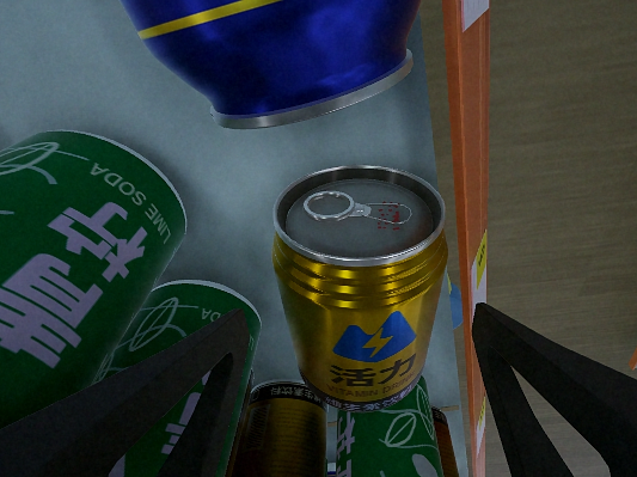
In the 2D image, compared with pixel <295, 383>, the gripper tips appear higher.
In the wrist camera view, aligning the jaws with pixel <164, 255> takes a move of 76 millimetres left and 14 millimetres up.
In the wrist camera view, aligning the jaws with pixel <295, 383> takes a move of 49 millimetres left and 134 millimetres down.
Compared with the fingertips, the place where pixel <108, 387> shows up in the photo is lower.
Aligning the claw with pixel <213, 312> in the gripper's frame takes 72 millimetres left and 28 millimetres down.
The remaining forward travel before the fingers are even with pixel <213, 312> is 36 millimetres.
